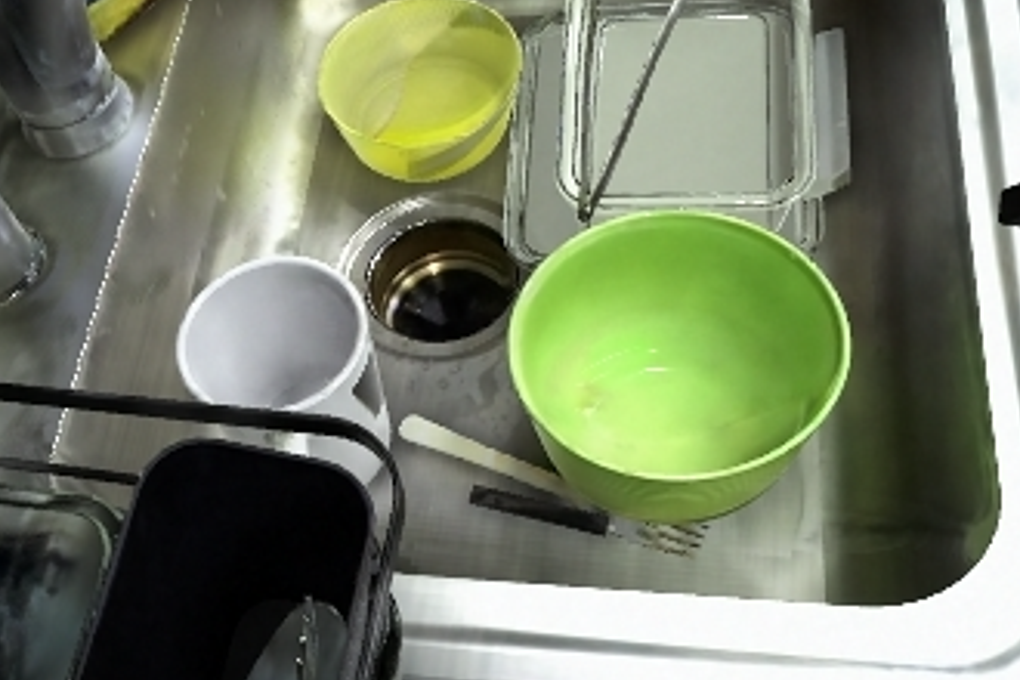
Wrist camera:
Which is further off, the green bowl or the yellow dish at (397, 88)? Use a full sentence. Of the green bowl and the yellow dish at (397, 88), the one sitting further away is the yellow dish.
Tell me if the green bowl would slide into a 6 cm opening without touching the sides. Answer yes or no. no
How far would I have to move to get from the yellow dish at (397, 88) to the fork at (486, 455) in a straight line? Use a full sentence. The fork at (486, 455) lies at a distance from the yellow dish at (397, 88) of about 26.9 cm.
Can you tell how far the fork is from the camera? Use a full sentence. Relative to the camera, the fork sits at a depth of 57.1 cm.
